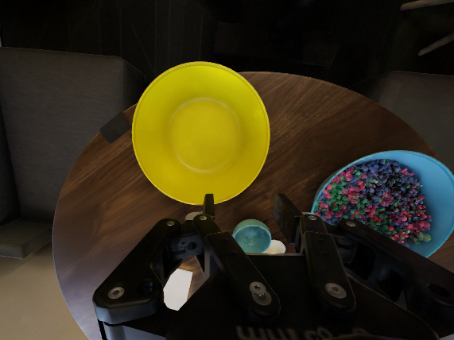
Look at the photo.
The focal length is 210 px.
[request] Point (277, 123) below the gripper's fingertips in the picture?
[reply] No.
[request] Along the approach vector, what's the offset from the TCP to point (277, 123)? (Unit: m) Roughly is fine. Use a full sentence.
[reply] Along the tool axis, point (277, 123) sits beyond the tool tip by 0.17 m.
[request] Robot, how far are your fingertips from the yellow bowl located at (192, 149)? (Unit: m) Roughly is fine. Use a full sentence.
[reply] The gap between the jaw tips and the yellow bowl located at (192, 149) is about 0.18 m.
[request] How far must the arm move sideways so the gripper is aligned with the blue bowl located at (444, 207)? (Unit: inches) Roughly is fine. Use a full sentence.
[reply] For the fingers to line up with the blue bowl located at (444, 207), the hand should shift 11 in right.
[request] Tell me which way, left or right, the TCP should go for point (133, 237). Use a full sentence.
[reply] The lateral correction needed for point (133, 237) is to the left.
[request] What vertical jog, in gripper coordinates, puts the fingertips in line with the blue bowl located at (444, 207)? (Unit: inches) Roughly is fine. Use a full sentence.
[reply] The up/down offset of the blue bowl located at (444, 207) from the tool axis, in the gripper frame, is 2 in down.
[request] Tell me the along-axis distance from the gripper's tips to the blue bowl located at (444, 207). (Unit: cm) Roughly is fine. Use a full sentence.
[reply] Along the tool axis, the blue bowl located at (444, 207) sits beyond the tool tip by 9 cm.
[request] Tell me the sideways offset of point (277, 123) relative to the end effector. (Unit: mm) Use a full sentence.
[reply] I need to move sideways to line up with point (277, 123), and the move is 76 mm right.
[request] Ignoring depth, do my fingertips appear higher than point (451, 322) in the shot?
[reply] Yes.
